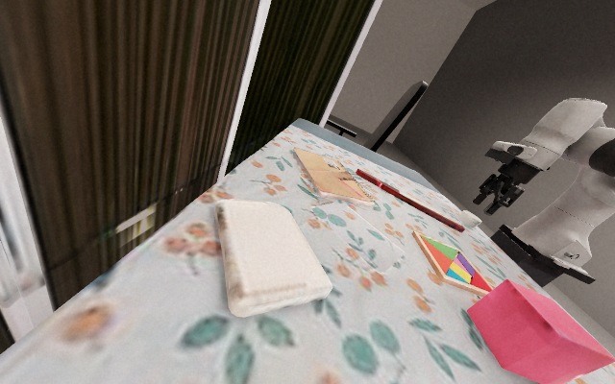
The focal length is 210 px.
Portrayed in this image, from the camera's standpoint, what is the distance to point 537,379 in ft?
0.77

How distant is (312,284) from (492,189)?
2.334ft

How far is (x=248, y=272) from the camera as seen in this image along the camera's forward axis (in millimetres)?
185

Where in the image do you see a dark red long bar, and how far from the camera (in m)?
[410,202], 0.585 m

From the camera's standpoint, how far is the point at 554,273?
2.253 feet

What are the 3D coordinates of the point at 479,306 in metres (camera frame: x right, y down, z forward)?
(0.230, 0.153, 0.278)

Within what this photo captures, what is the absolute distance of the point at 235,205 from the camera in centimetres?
25.4

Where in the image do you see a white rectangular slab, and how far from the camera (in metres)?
(274,256), 0.212 metres

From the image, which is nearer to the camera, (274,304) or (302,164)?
(274,304)

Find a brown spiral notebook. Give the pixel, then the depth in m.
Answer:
(328, 171), 0.513 m

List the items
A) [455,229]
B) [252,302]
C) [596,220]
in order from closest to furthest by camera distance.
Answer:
[252,302], [455,229], [596,220]

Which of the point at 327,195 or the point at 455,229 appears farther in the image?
the point at 455,229

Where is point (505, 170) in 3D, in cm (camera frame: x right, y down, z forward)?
(55.9, -6.1, 58.9)

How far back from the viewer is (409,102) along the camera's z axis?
1009 millimetres

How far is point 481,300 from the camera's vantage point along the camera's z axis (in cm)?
27.9

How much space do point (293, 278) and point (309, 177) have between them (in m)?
0.28

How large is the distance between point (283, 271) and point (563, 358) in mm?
300

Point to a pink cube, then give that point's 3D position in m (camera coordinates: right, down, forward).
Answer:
[525, 348], at (0.230, 0.165, 0.221)

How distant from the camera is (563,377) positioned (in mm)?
227

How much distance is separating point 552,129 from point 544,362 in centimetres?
57.6

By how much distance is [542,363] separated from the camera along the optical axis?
22.1 centimetres

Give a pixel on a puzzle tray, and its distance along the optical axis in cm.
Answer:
[452,279], 33.2 cm
